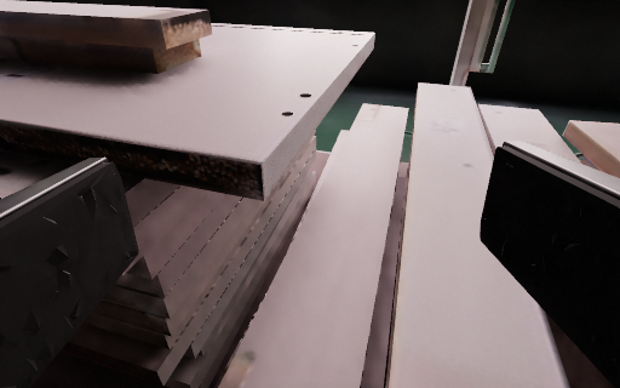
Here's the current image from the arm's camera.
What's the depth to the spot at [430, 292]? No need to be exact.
0.20m
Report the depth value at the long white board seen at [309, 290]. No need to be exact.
0.27m
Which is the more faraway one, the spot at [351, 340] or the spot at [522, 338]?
the spot at [351, 340]
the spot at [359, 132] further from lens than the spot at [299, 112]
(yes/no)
yes
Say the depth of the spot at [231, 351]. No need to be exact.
0.32m
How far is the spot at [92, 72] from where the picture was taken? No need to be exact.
0.25m
